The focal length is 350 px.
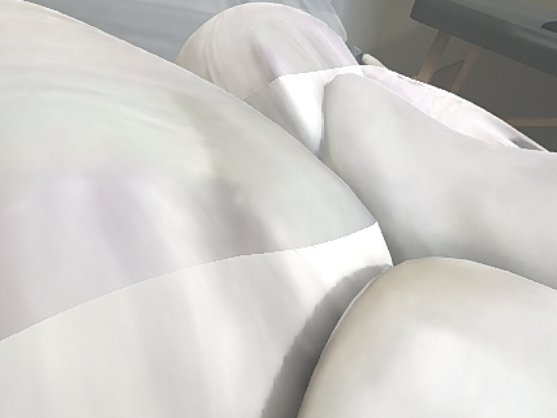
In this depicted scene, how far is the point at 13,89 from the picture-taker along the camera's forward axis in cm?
6.7

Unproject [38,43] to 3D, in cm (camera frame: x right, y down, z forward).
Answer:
(-5.4, -3.8, 8.2)

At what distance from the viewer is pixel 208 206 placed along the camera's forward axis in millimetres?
69

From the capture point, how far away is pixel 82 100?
0.070 meters

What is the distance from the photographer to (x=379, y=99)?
0.314 ft

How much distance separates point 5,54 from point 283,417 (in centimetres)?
9.0

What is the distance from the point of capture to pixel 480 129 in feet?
0.551

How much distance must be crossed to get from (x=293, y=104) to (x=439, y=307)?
67 mm

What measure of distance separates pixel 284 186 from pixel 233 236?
0.68 inches

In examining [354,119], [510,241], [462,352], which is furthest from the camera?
[354,119]

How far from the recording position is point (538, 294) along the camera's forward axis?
2.17 inches

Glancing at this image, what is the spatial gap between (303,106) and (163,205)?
0.178 ft

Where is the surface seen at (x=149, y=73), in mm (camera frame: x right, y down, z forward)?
(-33, -35, 90)

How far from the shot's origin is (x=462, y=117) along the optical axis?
0.172 m

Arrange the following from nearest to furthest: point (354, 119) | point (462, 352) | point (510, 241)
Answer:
point (462, 352), point (510, 241), point (354, 119)

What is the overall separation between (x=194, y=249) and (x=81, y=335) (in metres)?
0.020

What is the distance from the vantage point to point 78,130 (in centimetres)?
6.4

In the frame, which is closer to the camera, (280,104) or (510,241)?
(510,241)

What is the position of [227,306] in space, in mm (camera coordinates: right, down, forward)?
(-9, 17, 63)

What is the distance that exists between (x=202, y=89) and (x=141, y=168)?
40mm

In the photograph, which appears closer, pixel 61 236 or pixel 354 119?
pixel 61 236

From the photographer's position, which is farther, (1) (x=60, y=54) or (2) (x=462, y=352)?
(1) (x=60, y=54)

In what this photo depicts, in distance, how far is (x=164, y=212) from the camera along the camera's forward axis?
6.3 centimetres
